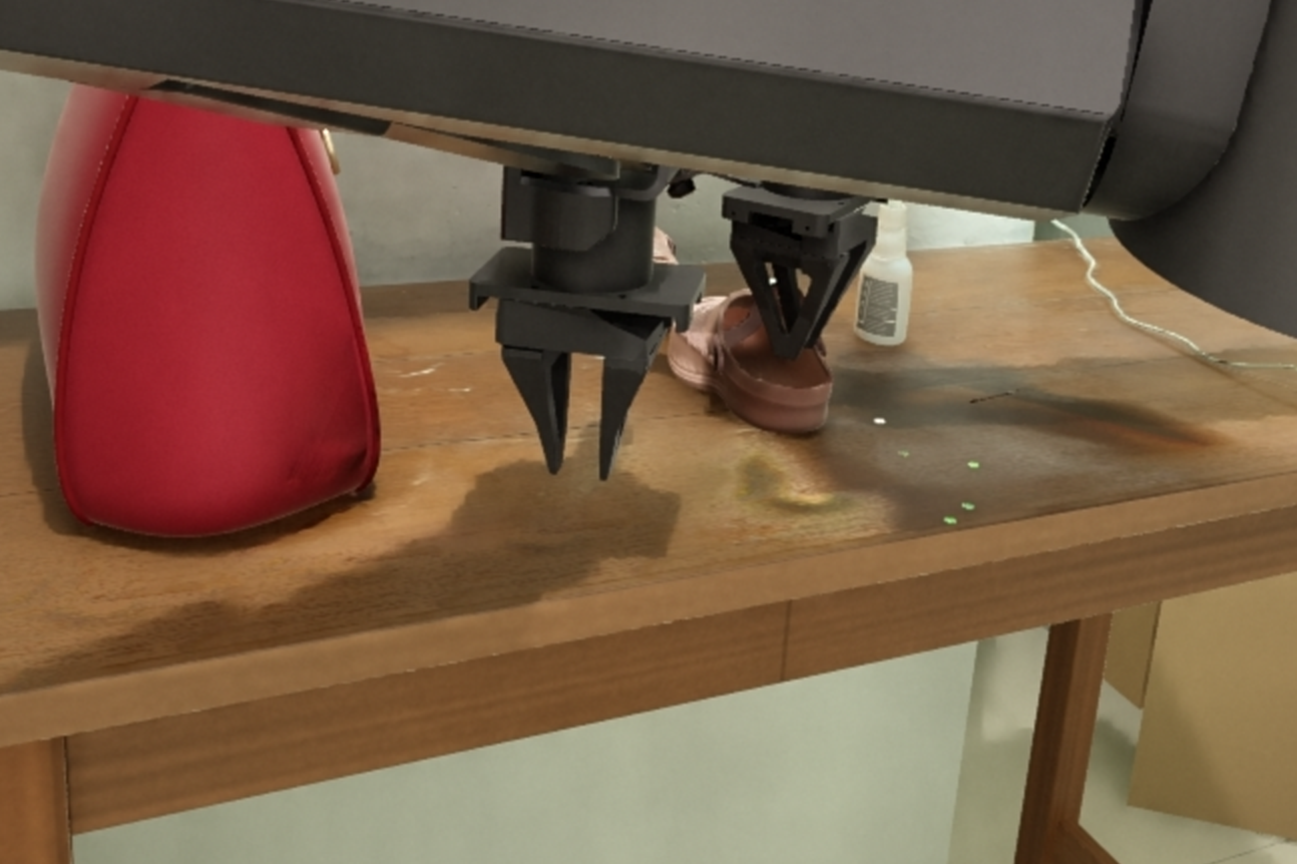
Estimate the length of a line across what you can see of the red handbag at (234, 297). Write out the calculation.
True size ≈ 15.0 cm
Edges: (38, 321), (358, 282)
Apparent size = √((358 - 38)² + (321 - 282)²) = 322 px
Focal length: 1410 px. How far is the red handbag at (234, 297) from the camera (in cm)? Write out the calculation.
Depth = focal length × true size / apparent size = 1410 × 15.0 / 322 = 65.7 cm
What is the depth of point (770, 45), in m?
0.307
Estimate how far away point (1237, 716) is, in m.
1.841
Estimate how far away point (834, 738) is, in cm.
141.0
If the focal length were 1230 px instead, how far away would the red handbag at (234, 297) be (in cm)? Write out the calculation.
Depth = focal length × true size / apparent size = 1230 × 15.0 / 322 = 57.3 cm
